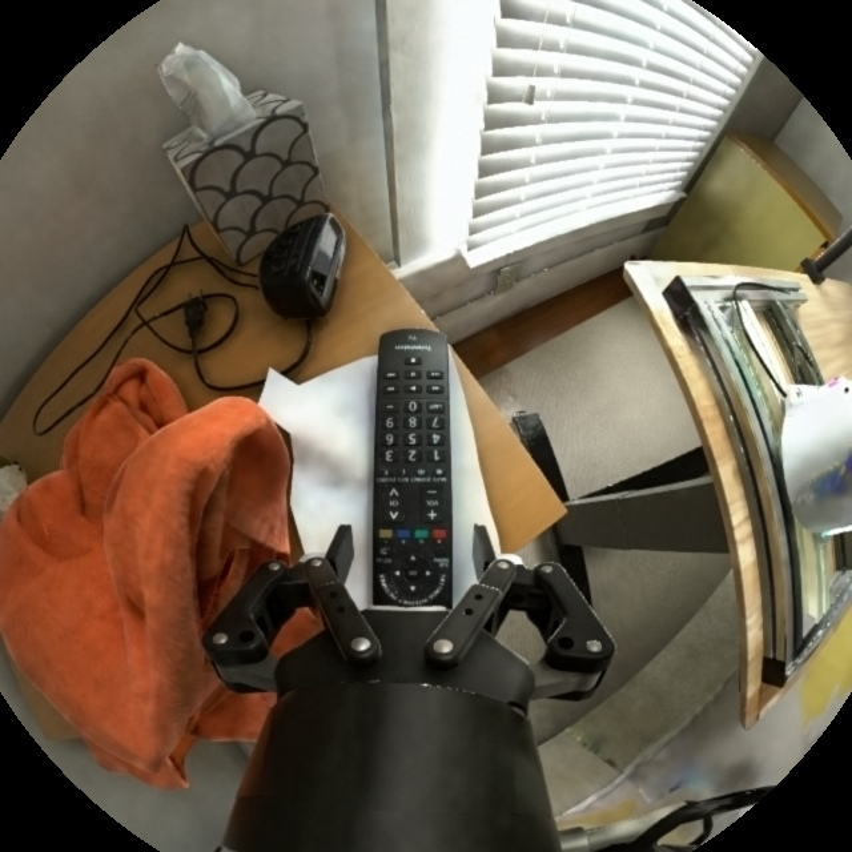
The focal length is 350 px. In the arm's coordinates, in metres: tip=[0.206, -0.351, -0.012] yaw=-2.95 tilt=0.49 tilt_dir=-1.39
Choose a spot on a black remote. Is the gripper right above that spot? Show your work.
Black remote: pixel (420, 434)
Going straight down, the gripper lands at: (413, 534)
Gap right in the image ≈ 0.004 m
Gap up in the image ≈ 0.061 m
Image right, in the arm's axes = (cos(yaw), sin(yaw)) = (cos(-2.95), sin(-2.95)) = (-0.982, -0.190)
Image up, in the arm's axes = (-sin(yaw), cos(yaw)) = (0.190, -0.982)
Move = gap right × image right + gap up × image up = 0.004 × (-0.982, -0.190) + 0.061 × (0.190, -0.982) = (0.008, -0.061) m
Target = tip + move = (0.206, -0.351) + (0.008, -0.061) = (0.214, -0.412) m
Distance to move = √(0.008² + (-0.061)²) = 0.062 m
Lined up (within 0.02 m)? 0.062 ≥ 0.02, so no
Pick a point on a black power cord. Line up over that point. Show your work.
Black power cord: pixel (192, 322)
Going straight down, the gripper lands at: (413, 534)
Gap right in the image ≈ -0.205 m
Gap up in the image ≈ 0.167 m
Image right, in the arm's axes = (cos(yaw), sin(yaw)) = (cos(-2.95), sin(-2.95)) = (-0.982, -0.190)
Image up, in the arm's axes = (-sin(yaw), cos(yaw)) = (0.190, -0.982)
Move = gap right × image right + gap up × image up = -0.205 × (-0.982, -0.190) + 0.167 × (0.190, -0.982) = (0.233, -0.125) m
Target = tip + move = (0.206, -0.351) + (0.233, -0.125) = (0.439, -0.476) m
Distance to move = √(0.233² + (-0.125)²) = 0.264 m
Lined up before the move (within 0.02 m)? 0.264 ≥ 0.02, so no
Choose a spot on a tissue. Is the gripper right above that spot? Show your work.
Tissue: pixel (221, 93)
Going straight down, the gripper lands at: (413, 534)
Gap right in the image ≈ -0.151 m
Gap up in the image ≈ 0.289 m
Image right, in the arm's axes = (cos(yaw), sin(yaw)) = (cos(-2.95), sin(-2.95)) = (-0.982, -0.190)
Image up, in the arm's axes = (-sin(yaw), cos(yaw)) = (0.190, -0.982)
Move = gap right × image right + gap up × image up = -0.151 × (-0.982, -0.190) + 0.289 × (0.190, -0.982) = (0.203, -0.255) m
Target = tip + move = (0.206, -0.351) + (0.203, -0.255) = (0.409, -0.606) m
Distance to move = √(0.203² + (-0.255)²) = 0.326 m
Lined up (within 0.02 m)? 0.326 ≥ 0.02, so no
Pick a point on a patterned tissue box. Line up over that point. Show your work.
Patterned tissue box: pixel (277, 195)
Going straight down, the gripper lands at: (413, 534)
Gap right in the image ≈ -0.130 m
Gap up in the image ≈ 0.280 m
Image right, in the arm's axes = (cos(yaw), sin(yaw)) = (cos(-2.95), sin(-2.95)) = (-0.982, -0.190)
Image up, in the arm's axes = (-sin(yaw), cos(yaw)) = (0.190, -0.982)
Move = gap right × image right + gap up × image up = -0.130 × (-0.982, -0.190) + 0.280 × (0.190, -0.982) = (0.181, -0.250) m
Target = tip + move = (0.206, -0.351) + (0.181, -0.250) = (0.387, -0.601) m
Distance to move = √(0.181² + (-0.250)²) = 0.309 m
Lined up before the move (within 0.02 m)? 0.309 ≥ 0.02, so no
